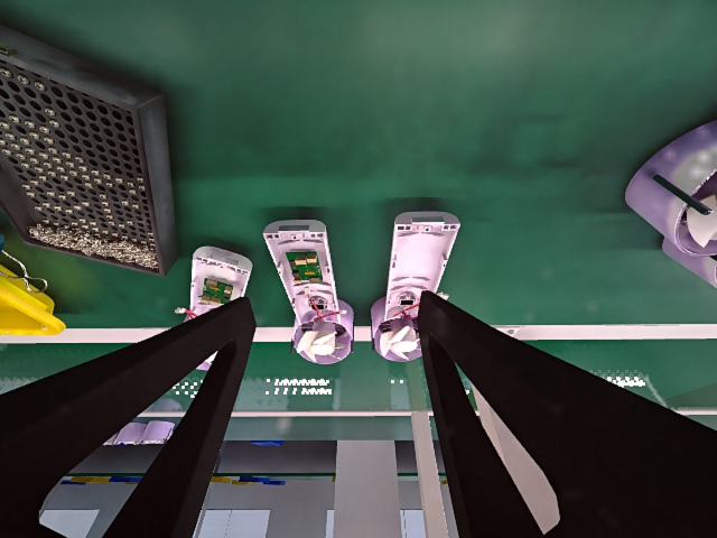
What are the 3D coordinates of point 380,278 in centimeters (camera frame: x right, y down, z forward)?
(2.1, 0.9, 24.4)

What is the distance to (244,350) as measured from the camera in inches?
3.33

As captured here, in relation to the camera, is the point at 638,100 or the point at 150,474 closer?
the point at 150,474

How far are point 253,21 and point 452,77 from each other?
0.095m

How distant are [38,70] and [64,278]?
0.735ft

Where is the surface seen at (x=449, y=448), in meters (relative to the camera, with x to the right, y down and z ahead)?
(0.023, 0.045, 0.063)

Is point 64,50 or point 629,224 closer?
point 64,50

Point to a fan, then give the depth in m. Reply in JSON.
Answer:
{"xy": [430, 251], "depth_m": 0.193}

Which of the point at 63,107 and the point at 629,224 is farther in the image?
the point at 629,224

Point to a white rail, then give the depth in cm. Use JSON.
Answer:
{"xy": [621, 334], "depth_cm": 32.9}

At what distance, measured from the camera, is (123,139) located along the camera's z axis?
0.451ft

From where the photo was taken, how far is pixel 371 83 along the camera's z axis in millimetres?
128

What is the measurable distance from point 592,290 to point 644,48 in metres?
0.216

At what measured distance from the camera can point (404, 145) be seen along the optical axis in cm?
15.1

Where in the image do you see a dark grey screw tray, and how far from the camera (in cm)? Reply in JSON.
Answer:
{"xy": [129, 158], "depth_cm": 14.6}

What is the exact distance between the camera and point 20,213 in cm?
16.6

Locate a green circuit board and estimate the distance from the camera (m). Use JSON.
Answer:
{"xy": [305, 270], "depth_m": 0.201}

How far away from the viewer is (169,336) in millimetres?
56

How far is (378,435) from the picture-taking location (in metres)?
0.889

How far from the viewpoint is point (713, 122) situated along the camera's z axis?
5.46 inches

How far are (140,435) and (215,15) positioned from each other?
1.010 meters
